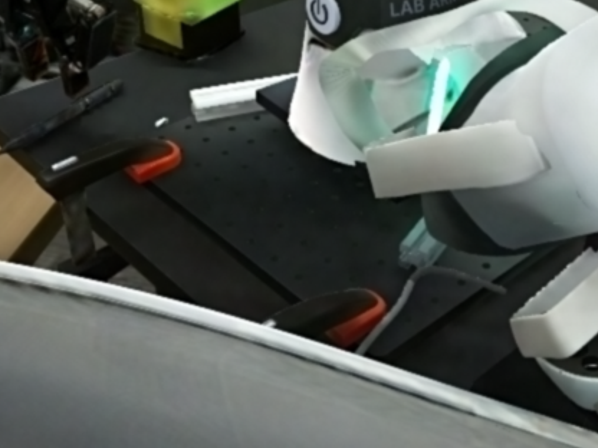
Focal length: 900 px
Tell me the distance from the camera to the pen located at (74, 109). Give it in inches. No need to be exact. Return JSON.
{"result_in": 30}
Any idea how far the pen located at (74, 109) is from point (564, 227)? Give it in inches. No need to be exact. Return JSON.
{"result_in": 19}
Range to point (194, 409)? Give it in inches. No need to be exact. Return JSON.
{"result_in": 12}
From the camera's point of view, is point (564, 227) or point (230, 3) farther away? Return JSON.
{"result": "point (230, 3)"}
Who is nearer to the camera, point (311, 418) or point (457, 165)? Return JSON.
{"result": "point (311, 418)"}
